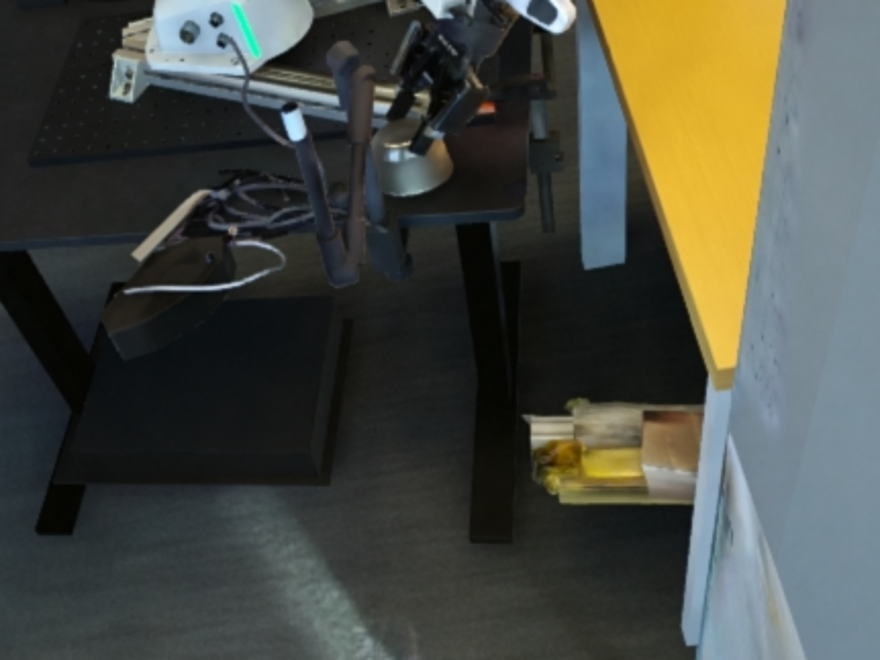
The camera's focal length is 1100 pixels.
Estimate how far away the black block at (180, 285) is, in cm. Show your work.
True span ≈ 17.5 cm
Endpoints: (108, 331), (232, 253)
Span in the image = √((232 − 108)² + (331 − 253)²) = 146 px
Depth = focal length × true span / span in the image = 1100 × 17.5 / 146 = 131.8 cm
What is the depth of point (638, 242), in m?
2.14
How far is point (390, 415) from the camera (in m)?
2.04
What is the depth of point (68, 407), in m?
2.24
